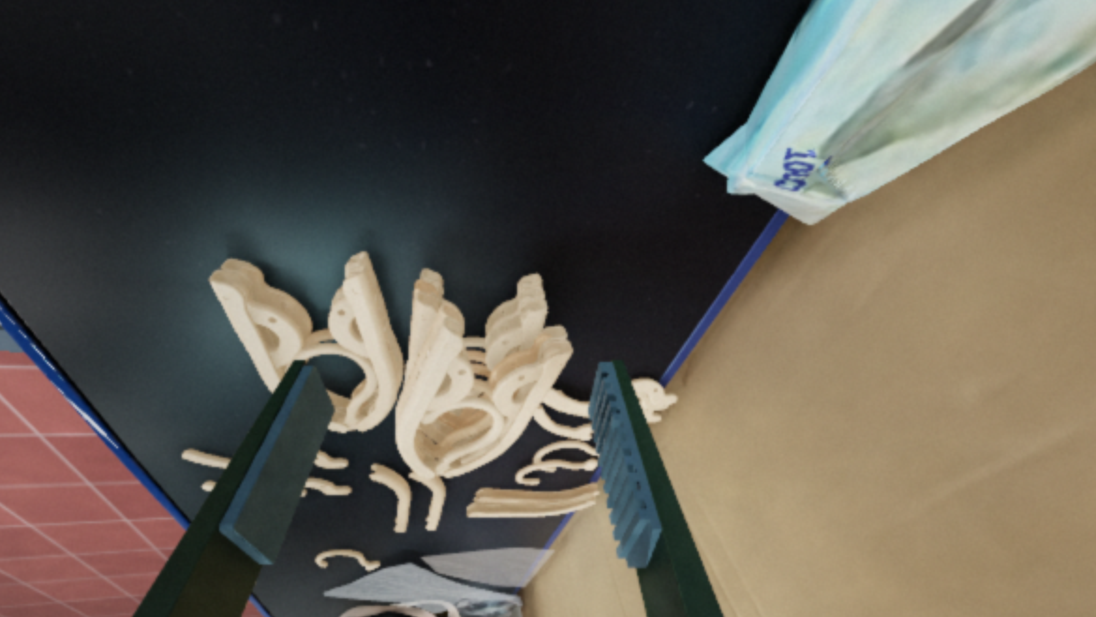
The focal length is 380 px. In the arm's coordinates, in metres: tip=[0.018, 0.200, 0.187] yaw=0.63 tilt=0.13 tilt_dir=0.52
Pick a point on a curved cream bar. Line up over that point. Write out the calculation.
Curved cream bar: at (581, 501)
Going straight down, the gripper lands at: (451, 236)
Gap right in the picture: about 0.108 m
Gap up in the picture: about -0.310 m
Picture right, in the arm's axes = (cos(yaw), sin(yaw)) = (cos(0.63), sin(0.63)) = (0.808, 0.589)
Picture up, in the arm's axes = (-sin(yaw), cos(yaw)) = (-0.589, 0.808)
Move = gap right * picture right + gap up * picture up = 0.108 * (0.808, 0.589) + (-0.310) * (-0.589, 0.808) = (0.270, -0.187) m
Target = tip + move = (0.018, 0.200) + (0.270, -0.187) = (0.288, 0.013) m
Length of the move = sqrt(0.270^2 + (-0.187)^2) = 0.328 m
Lined up to begin with (within 0.02 m)? 0.328 >= 0.02, so no
